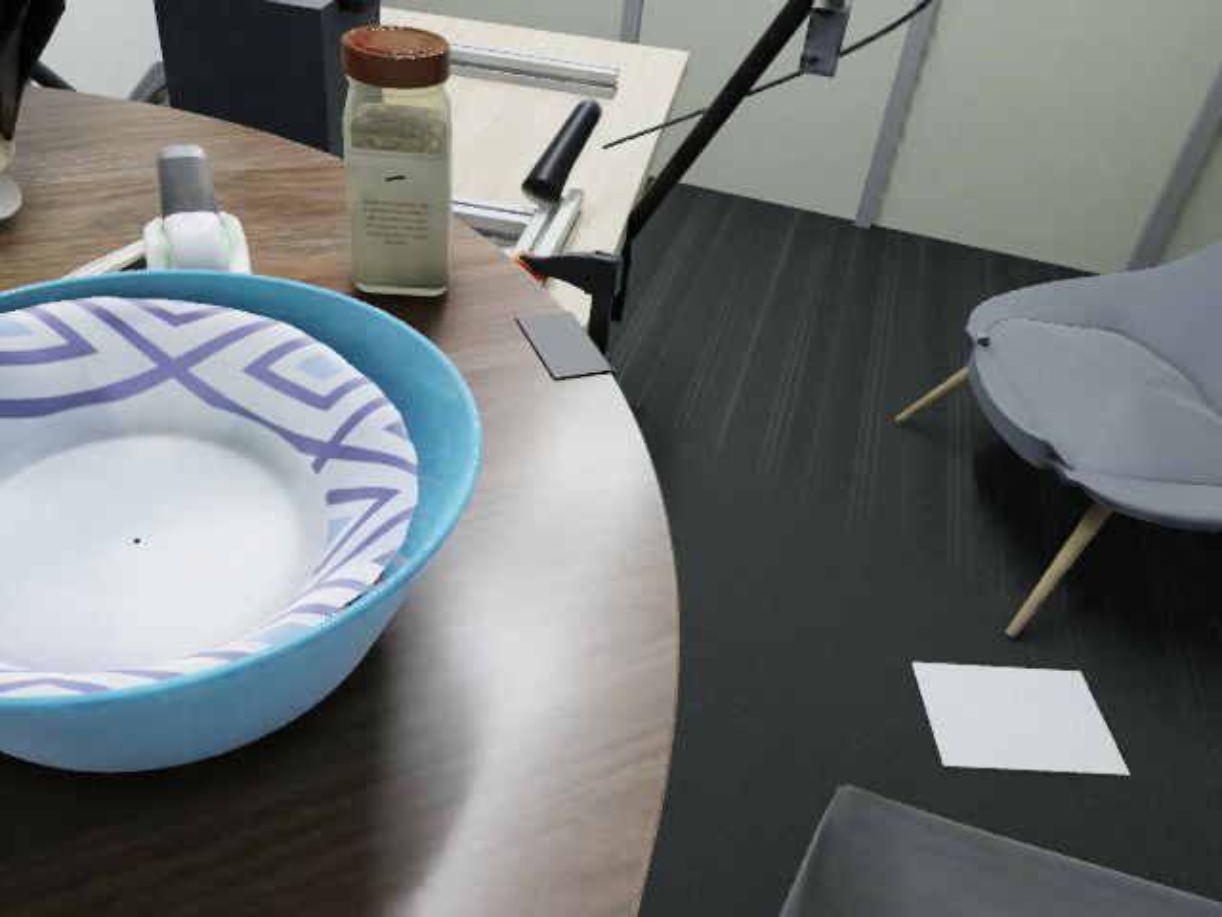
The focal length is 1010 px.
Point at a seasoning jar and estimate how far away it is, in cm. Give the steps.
Pixel: (394, 226)
Edge pixels: (397, 90), (397, 293)
Size in pixels = 293 - 90 = 203 px
Real size ~ 8.9 cm
Distance = focal length * real size / size in pixels = 1010 * 8.9 / 203 = 44.3 cm
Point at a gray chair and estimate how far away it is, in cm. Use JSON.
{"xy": [1064, 356], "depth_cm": 192.5}
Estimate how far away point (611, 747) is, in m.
0.280
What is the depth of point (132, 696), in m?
0.198
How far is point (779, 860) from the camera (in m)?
1.389
